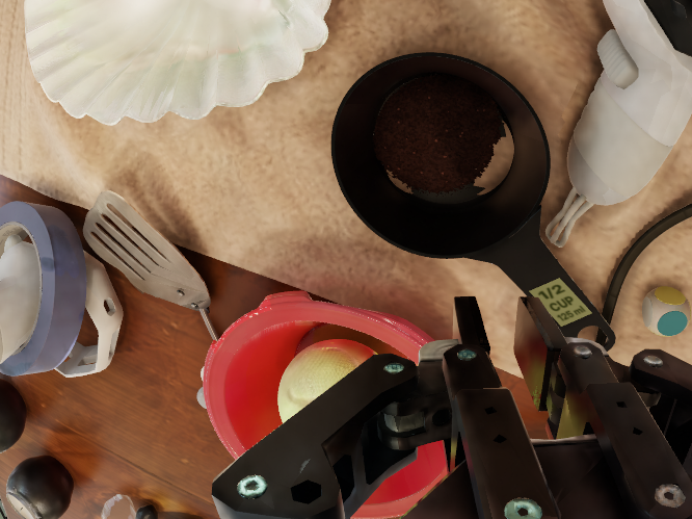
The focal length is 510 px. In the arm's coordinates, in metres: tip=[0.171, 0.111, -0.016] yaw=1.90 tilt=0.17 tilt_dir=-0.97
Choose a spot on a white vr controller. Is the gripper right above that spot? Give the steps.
White vr controller: at (664, 18)
Going straight down, the gripper lands at: (491, 244)
Offset right in the image ≈ 0.056 m
Offset up in the image ≈ 0.108 m
Image right, in the arm's axes = (cos(yaw), sin(yaw)) = (cos(1.90), sin(1.90)) = (-0.323, 0.946)
Image up, in the arm's axes = (-sin(yaw), cos(yaw)) = (-0.946, -0.323)
Move = offset right × image right + offset up × image up = 0.056 × (-0.323, 0.946) + 0.108 × (-0.946, -0.323) = (-0.120, 0.018) m
Goal = tip + move = (0.171, 0.111) + (-0.120, 0.018) = (0.051, 0.129) m
Distance to move = √((-0.120)² + 0.018²) = 0.121 m
Lined up (within 0.02 m)? 0.121 ≥ 0.02, so no
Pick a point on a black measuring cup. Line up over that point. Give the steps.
Black measuring cup: at (532, 267)
Going straight down, the gripper lands at: (491, 244)
Offset right in the image ≈ 0.017 m
Offset up in the image ≈ 0.001 m
Image right, in the arm's axes = (cos(yaw), sin(yaw)) = (cos(1.90), sin(1.90)) = (-0.323, 0.946)
Image up, in the arm's axes = (-sin(yaw), cos(yaw)) = (-0.946, -0.323)
Move = offset right × image right + offset up × image up = 0.017 × (-0.323, 0.946) + 0.001 × (-0.946, -0.323) = (-0.006, 0.016) m
Goal = tip + move = (0.171, 0.111) + (-0.006, 0.016) = (0.165, 0.127) m
Distance to move = √((-0.006)² + 0.016²) = 0.017 m
Already lined up (within 0.02 m)? 0.017 < 0.02, so yes
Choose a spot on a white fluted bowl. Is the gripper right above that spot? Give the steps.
White fluted bowl: at (161, 5)
Going straight down, the gripper lands at: (491, 244)
Offset right in the image ≈ -0.165 m
Offset up in the image ≈ 0.129 m
Image right, in the arm's axes = (cos(yaw), sin(yaw)) = (cos(1.90), sin(1.90)) = (-0.323, 0.946)
Image up, in the arm's axes = (-sin(yaw), cos(yaw)) = (-0.946, -0.323)
Move = offset right × image right + offset up × image up = -0.165 × (-0.323, 0.946) + 0.129 × (-0.946, -0.323) = (-0.069, -0.198) m
Goal = tip + move = (0.171, 0.111) + (-0.069, -0.198) = (0.102, -0.087) m
Distance to move = √((-0.069)² + (-0.198)²) = 0.210 m
Lined up (within 0.02 m)? 0.210 ≥ 0.02, so no
